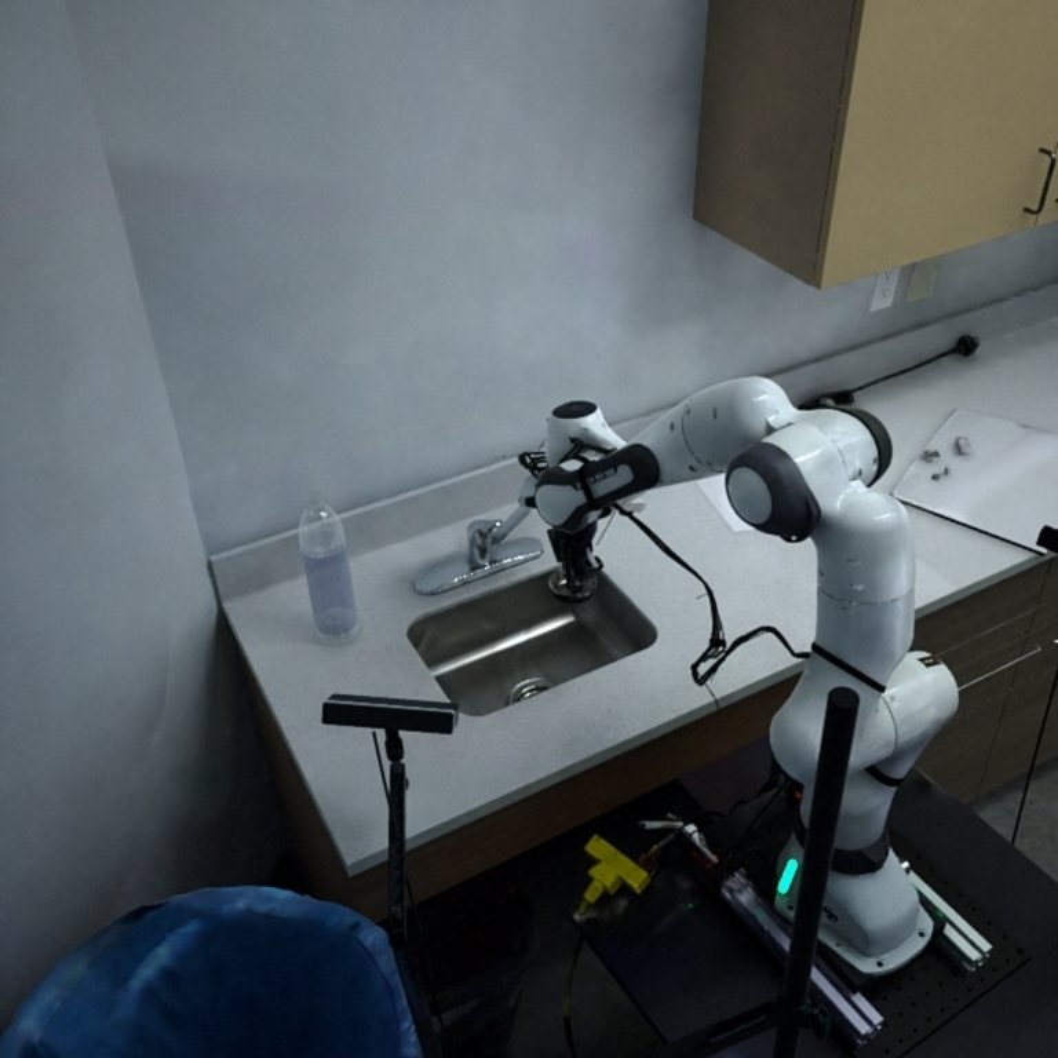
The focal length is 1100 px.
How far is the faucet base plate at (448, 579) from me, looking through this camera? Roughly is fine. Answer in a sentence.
The faucet base plate at (448, 579) sits about 2.0 m away.
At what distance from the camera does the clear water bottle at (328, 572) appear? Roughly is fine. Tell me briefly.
1.8 m, roughly.
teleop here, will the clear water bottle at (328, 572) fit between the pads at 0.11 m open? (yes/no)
yes
